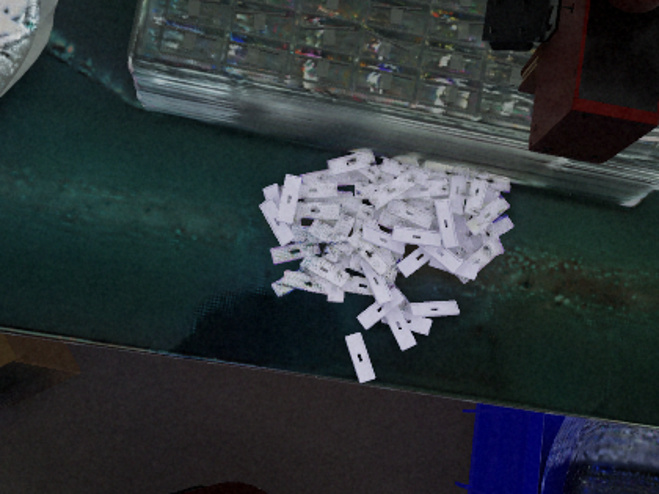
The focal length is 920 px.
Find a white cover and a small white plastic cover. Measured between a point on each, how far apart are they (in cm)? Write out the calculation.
White cover: pixel (399, 232), depth ≈ 68.4 cm
Small white plastic cover: pixel (378, 267), depth ≈ 67.6 cm
Gap in the image plane ≈ 3.0 cm
Depth gap = 68.4 - 67.6 = 0.8 cm
Straight-line distance = √(gap in the image plane² + depth gap²) = √(3.0² + 0.8²) = 3.1 cm
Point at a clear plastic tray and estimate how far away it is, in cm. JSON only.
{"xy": [353, 93], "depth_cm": 60.0}
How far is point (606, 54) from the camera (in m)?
0.435
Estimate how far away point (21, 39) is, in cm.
67.4
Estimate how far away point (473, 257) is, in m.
0.687
